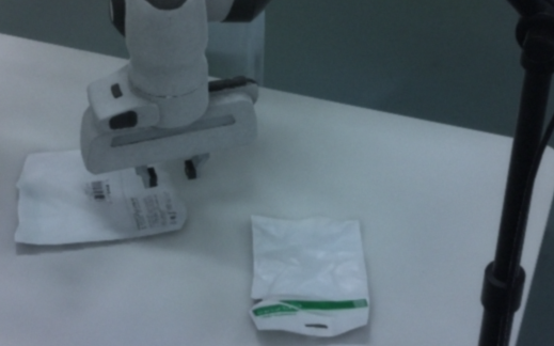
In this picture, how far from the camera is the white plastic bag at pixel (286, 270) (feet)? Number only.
6.3
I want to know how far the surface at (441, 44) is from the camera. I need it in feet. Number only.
11.2
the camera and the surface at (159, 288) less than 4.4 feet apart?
No.
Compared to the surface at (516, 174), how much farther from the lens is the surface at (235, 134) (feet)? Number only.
1.9
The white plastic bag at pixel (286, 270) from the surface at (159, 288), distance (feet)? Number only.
0.5
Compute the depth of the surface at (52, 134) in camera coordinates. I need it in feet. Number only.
6.9
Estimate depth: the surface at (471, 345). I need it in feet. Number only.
6.2
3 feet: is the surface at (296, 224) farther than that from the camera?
Yes.
